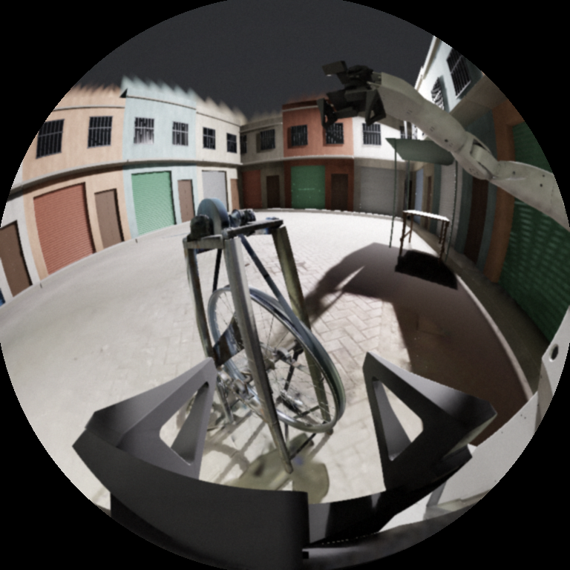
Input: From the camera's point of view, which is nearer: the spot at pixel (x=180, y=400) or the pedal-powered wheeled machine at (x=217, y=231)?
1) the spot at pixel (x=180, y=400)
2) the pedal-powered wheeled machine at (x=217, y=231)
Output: 1
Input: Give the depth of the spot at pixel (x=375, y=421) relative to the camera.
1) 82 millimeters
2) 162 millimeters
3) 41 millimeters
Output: 1
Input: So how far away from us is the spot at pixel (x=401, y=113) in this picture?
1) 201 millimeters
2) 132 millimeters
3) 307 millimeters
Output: 3
